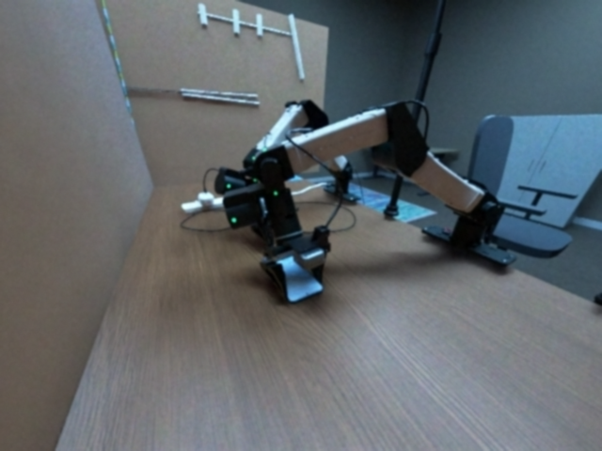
Prompt: How far away from the viewer does the white power strip located at (193, 206) sit? Tell me briefly.
Response: 0.744 m from the camera.

Prompt: Which is farther out, the spot at pixel (117, 69) or the spot at pixel (497, 157)? Tell me briefly.
Response: The spot at pixel (497, 157) is more distant.

Prompt: Please report the distance between the lens and the spot at pixel (242, 83). Tell me briefly.
Response: Roughly 1.052 m from the viewpoint.

